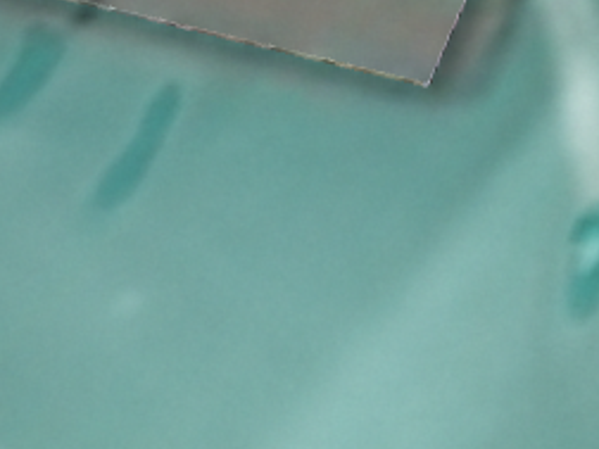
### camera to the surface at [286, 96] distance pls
approximately 0.345m

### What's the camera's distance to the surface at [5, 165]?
approximately 0.342m

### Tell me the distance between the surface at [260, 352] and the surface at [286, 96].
approximately 0.052m

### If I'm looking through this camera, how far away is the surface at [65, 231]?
approximately 0.332m

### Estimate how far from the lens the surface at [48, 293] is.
approximately 0.325m

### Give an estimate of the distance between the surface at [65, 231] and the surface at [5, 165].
approximately 0.019m

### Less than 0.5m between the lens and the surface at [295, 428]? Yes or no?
yes

